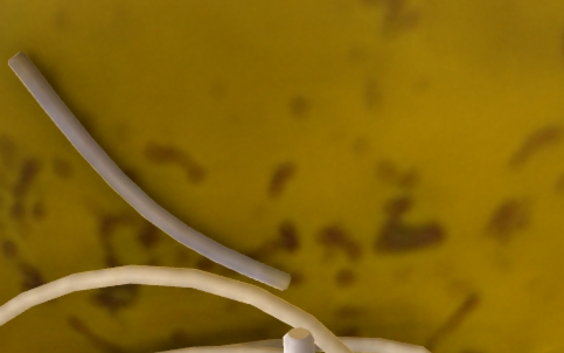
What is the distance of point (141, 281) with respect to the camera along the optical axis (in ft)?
0.406

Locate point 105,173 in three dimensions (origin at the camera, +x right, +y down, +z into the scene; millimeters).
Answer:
(-33, -1, 144)

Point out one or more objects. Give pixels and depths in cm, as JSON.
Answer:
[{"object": "short white tube", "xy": [297, 347], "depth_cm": 8.6}, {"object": "coiled white wire", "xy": [342, 347], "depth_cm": 12.0}, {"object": "short curved tube", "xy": [181, 233], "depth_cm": 14.9}]

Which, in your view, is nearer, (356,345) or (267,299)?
(267,299)

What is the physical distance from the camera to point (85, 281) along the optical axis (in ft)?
0.416

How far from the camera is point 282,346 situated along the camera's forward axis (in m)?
0.155

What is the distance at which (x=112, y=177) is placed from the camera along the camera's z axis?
0.474 feet

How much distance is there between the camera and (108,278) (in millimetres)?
125

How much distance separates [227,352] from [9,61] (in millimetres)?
67

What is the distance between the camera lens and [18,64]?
0.445ft

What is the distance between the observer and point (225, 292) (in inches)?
4.75

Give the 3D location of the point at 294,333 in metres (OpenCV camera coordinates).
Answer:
(0.001, 0.018, 0.087)

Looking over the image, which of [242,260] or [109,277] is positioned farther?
[242,260]

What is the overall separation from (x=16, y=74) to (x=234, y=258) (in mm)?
52

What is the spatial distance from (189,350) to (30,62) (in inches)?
2.45

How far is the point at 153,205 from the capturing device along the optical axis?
14.8 centimetres

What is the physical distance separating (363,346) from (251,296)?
0.127ft
